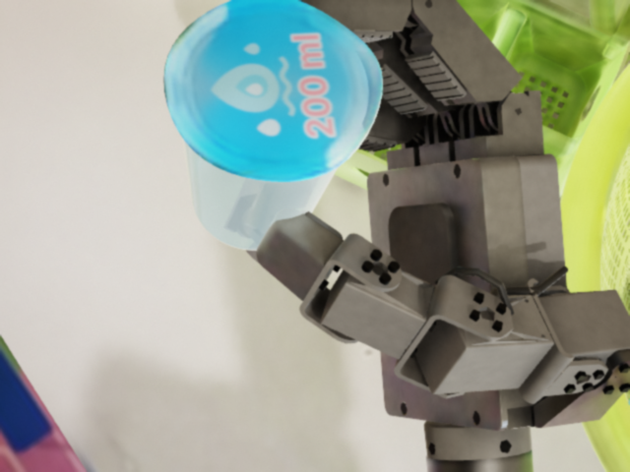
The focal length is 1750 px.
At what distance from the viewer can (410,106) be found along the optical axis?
68.2 centimetres

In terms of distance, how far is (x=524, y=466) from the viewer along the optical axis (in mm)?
681

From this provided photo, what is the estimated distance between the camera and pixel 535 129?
662 millimetres

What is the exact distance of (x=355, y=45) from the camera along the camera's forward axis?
58.1 centimetres

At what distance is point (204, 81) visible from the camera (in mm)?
569

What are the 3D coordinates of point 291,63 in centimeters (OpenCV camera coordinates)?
(-0.8, -5.7, 57.6)

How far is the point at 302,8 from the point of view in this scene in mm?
587

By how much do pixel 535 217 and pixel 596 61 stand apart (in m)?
0.340

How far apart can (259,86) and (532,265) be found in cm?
14.2

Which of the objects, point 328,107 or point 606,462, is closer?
point 328,107

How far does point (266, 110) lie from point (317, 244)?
2.26 inches

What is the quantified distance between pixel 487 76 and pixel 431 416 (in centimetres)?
13.9

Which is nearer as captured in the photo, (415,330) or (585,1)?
(415,330)

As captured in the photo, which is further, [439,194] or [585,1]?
[585,1]

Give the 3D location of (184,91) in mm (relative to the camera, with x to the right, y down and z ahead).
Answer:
(-42, -47, 566)

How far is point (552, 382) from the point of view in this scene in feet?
2.025

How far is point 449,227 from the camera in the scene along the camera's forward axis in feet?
2.176
